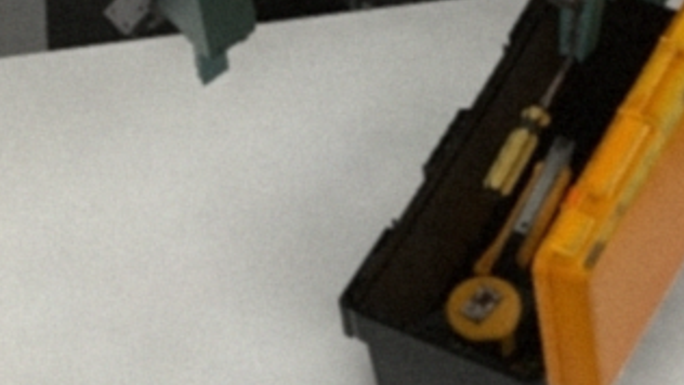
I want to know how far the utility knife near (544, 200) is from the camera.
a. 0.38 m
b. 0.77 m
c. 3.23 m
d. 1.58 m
c
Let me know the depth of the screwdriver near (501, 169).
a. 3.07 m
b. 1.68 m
a
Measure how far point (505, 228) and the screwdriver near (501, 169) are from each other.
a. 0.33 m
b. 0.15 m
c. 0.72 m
b
